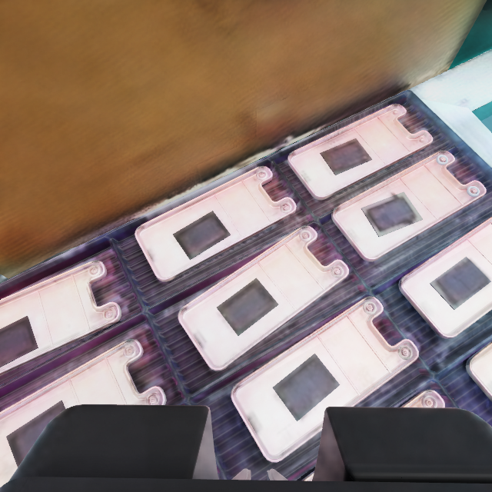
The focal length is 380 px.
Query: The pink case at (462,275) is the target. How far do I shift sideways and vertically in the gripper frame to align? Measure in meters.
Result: right by 0.127; up by 0.036
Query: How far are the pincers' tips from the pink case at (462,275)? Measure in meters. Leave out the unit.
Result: 0.174
